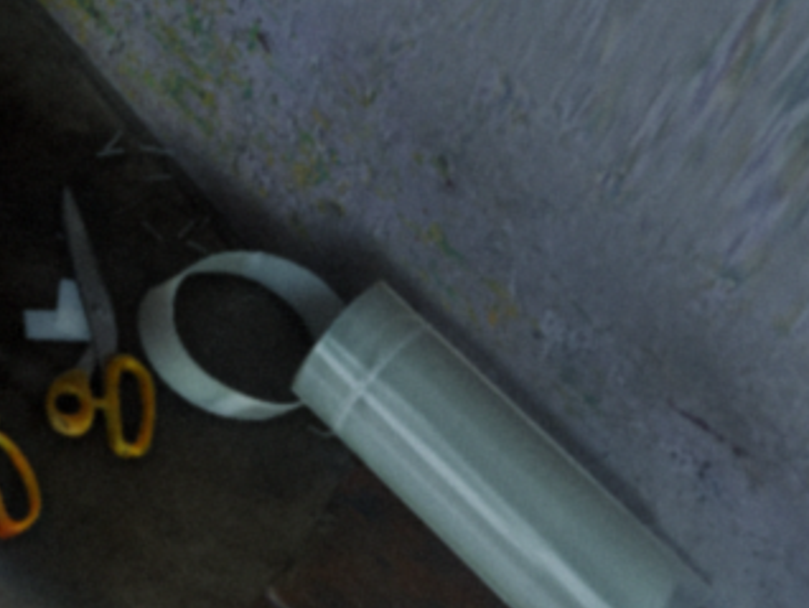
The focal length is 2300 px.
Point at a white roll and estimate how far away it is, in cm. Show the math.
Position in the image: (461, 461)
Edge pixels: (445, 541), (544, 435)
Apparent span = √((544 - 445)² + (541 - 435)²) = 145 px
Physical span ≈ 10.9 cm
Depth = focal length · physical span / apparent span = 2300 · 10.9 / 145 = 172.9 cm
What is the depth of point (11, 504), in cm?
165.4
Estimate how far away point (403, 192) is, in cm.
176.7
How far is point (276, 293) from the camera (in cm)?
186.4
